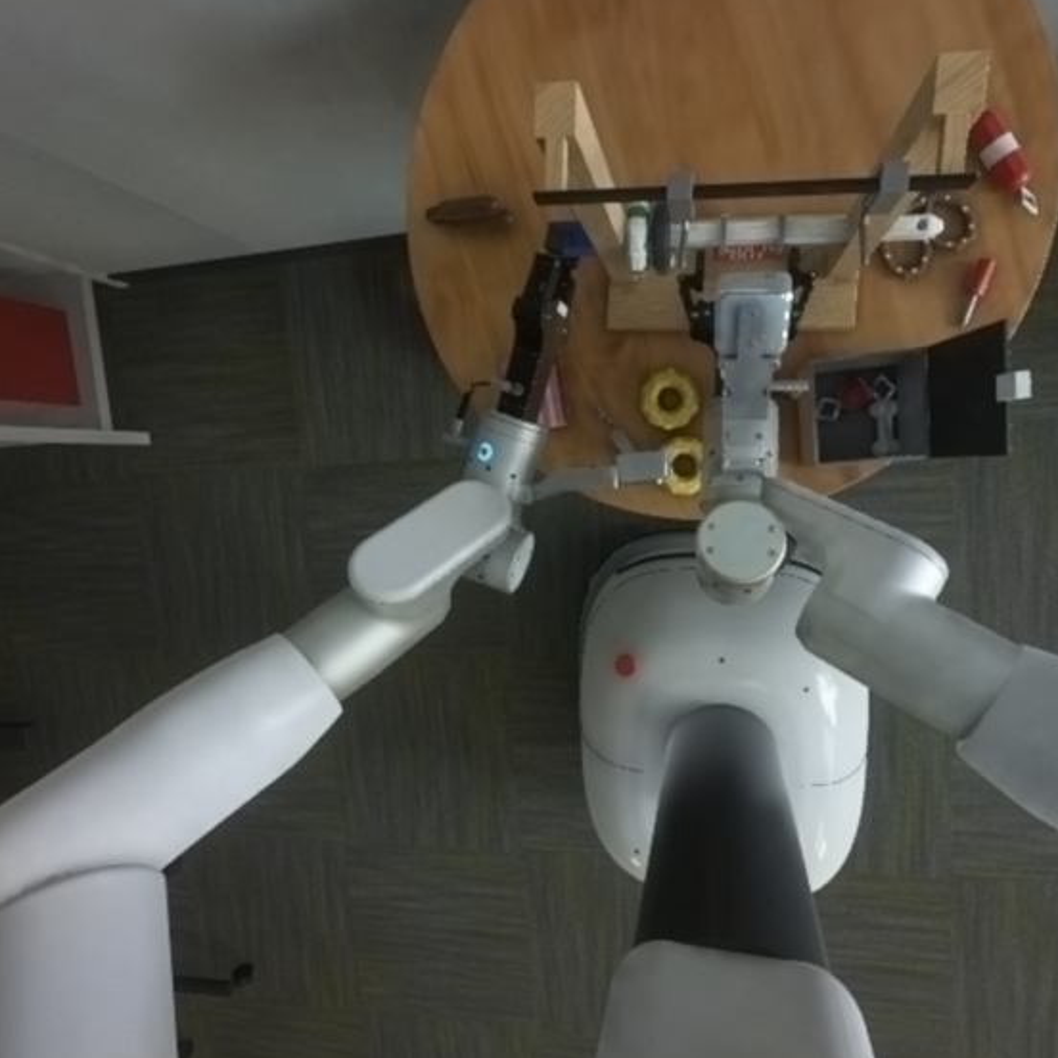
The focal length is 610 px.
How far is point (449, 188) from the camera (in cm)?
60.6
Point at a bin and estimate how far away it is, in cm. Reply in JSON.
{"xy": [968, 411], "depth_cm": 43.4}
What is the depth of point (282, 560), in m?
1.57
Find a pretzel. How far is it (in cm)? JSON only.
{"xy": [970, 230], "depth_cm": 52.2}
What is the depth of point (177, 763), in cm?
36.0
